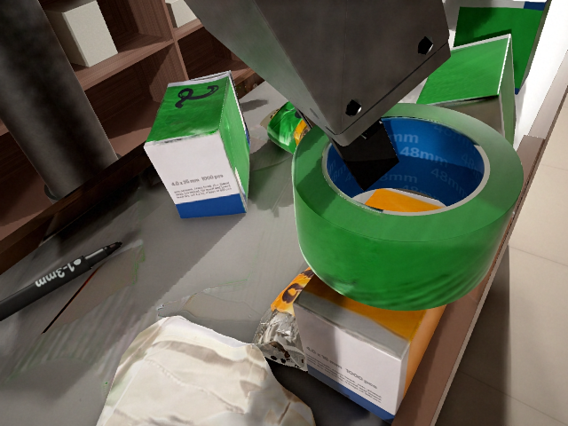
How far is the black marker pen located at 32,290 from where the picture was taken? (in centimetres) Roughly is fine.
35
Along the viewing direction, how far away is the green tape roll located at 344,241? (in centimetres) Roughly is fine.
16
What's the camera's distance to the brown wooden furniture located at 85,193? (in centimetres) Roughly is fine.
44
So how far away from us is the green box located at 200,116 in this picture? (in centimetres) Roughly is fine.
38
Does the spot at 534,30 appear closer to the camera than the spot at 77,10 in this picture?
yes
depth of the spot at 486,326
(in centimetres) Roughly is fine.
134
